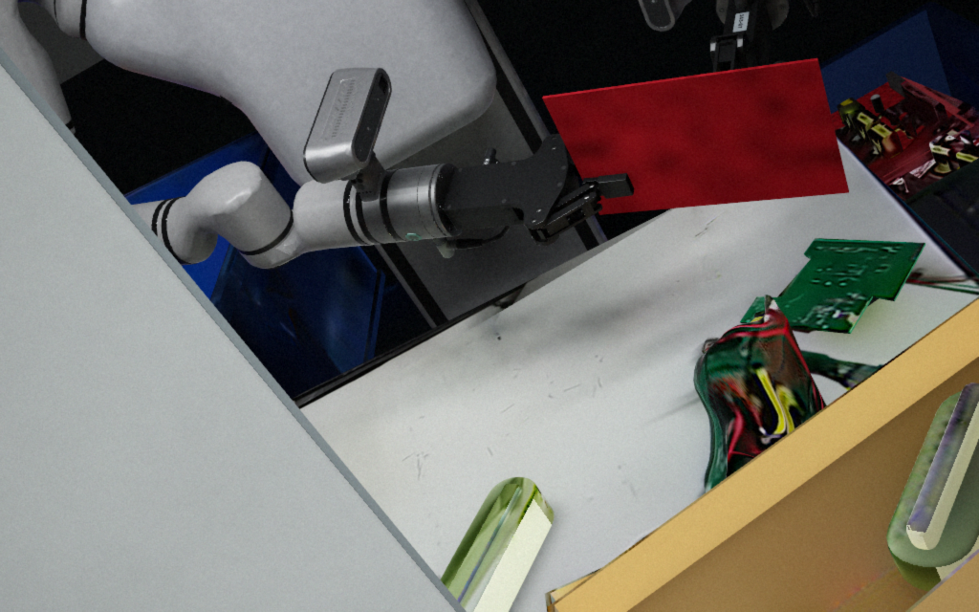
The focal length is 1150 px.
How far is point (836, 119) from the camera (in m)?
1.552
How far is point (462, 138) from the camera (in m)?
1.211
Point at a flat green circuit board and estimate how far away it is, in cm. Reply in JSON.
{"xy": [854, 266], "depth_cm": 85.5}
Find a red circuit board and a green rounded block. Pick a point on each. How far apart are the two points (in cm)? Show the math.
Red circuit board: at (671, 138), depth ≈ 77.6 cm
Green rounded block: at (498, 560), depth ≈ 80.5 cm
Offset across the image ≈ 31.4 cm
Depth offset = 80.5 - 77.6 = 2.9 cm
Distance = √(offset across the image² + depth offset²) = √(31.4² + 2.9²) = 31.5 cm
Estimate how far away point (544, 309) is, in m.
1.064
